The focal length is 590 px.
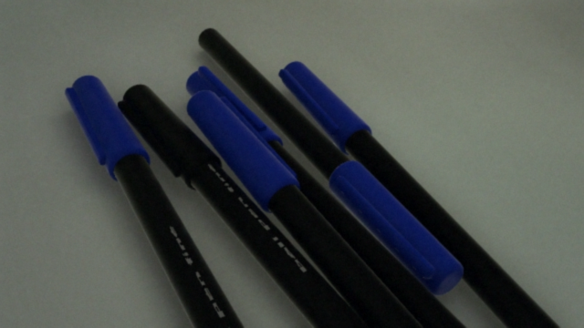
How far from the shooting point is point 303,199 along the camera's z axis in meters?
0.150

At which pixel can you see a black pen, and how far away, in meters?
(144, 189), 0.151 meters

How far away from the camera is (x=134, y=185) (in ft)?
0.503

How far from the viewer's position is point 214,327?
4.78 inches

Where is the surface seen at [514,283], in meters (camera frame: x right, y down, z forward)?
(0.054, 0.029, 0.141)

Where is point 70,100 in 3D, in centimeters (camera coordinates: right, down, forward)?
(-6.9, -2.0, 18.3)

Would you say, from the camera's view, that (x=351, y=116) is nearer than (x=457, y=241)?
No

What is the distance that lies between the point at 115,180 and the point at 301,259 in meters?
0.061

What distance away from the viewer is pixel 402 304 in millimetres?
135

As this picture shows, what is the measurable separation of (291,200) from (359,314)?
0.110 ft

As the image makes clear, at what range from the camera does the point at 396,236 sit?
0.484 feet

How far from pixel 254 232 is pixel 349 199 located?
0.030 m

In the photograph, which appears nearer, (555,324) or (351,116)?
(555,324)

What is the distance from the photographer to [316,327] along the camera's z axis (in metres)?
0.130

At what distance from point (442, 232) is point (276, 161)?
48 millimetres

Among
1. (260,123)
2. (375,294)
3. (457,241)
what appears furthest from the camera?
(260,123)

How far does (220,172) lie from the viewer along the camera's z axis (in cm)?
16.1

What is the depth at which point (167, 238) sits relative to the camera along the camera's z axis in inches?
5.49
